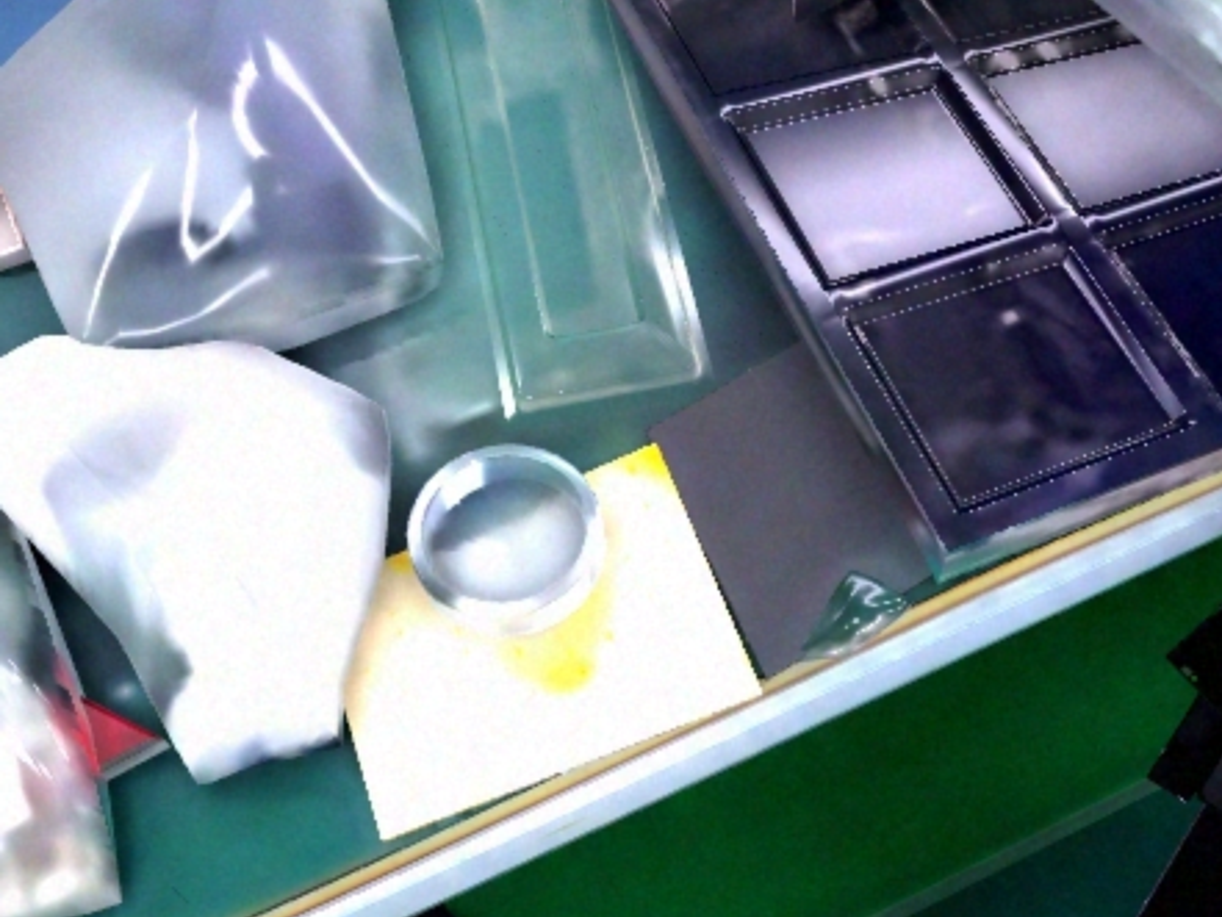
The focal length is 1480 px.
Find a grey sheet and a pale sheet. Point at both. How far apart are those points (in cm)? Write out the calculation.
Grey sheet: pixel (752, 452), depth ≈ 53.7 cm
Pale sheet: pixel (508, 718), depth ≈ 49.1 cm
Difference in the image plane ≈ 12.2 cm
Depth difference = 53.7 - 49.1 = 4.6 cm
Total distance = √(difference in the image plane² + depth difference²) = √(12.2² + 4.6²) = 13.0 cm
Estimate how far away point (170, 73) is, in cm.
56.7
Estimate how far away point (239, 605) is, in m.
0.47
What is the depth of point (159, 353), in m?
0.54
